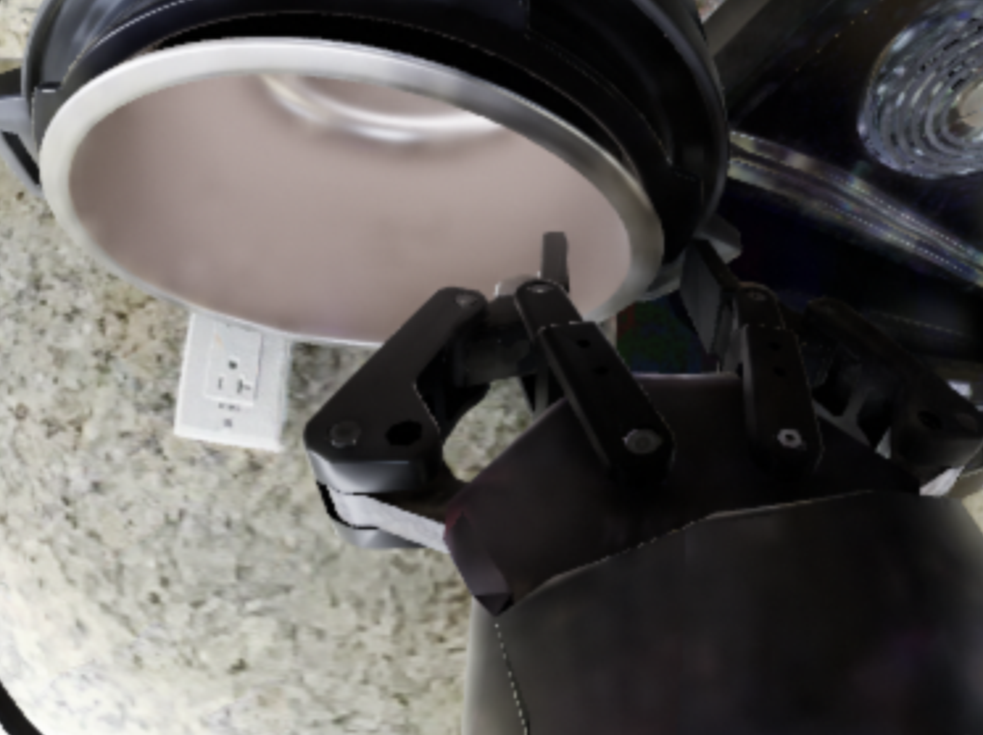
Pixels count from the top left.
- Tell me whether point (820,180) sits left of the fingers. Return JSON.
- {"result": false}
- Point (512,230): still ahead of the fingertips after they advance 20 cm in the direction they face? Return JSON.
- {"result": false}
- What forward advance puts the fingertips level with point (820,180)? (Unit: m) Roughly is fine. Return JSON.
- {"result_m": 0.20}
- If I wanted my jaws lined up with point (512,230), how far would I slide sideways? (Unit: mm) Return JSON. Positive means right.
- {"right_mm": -40}
